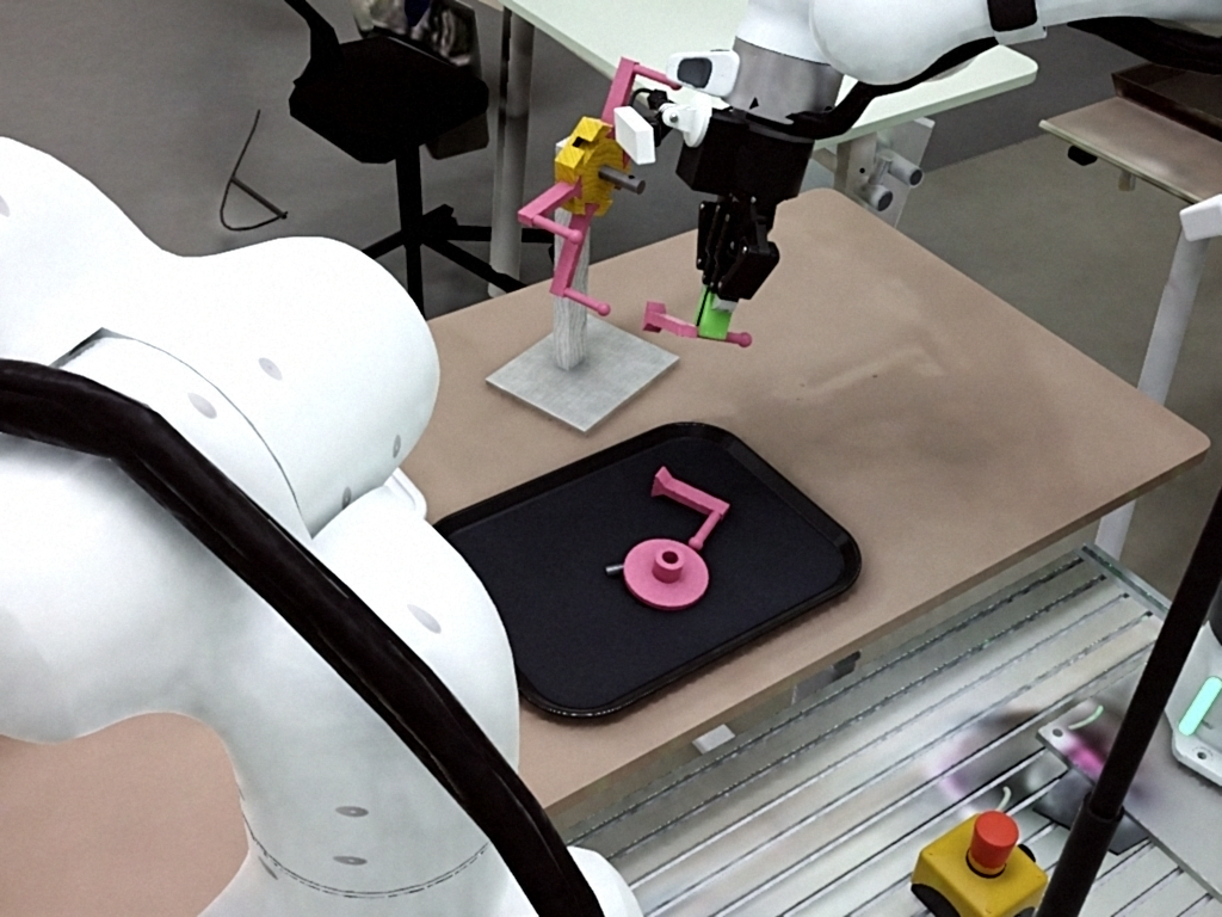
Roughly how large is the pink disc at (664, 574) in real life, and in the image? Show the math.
Physical size ≈ 7.4 cm
Edges: (625, 561), (706, 588)
Size in the image = √((706 − 625)² + (588 − 561)²) = 85 px
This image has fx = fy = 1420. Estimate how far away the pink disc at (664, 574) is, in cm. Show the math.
Depth = focal length × physical size / size in the image = 1420 × 7.4 / 85 = 123.6 cm
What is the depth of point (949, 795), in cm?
124.4
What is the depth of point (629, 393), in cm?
143.8
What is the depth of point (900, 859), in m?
1.193
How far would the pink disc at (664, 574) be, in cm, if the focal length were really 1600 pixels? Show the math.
Depth = focal length × physical size / size in the image = 1600 × 7.4 / 85 = 139.3 cm
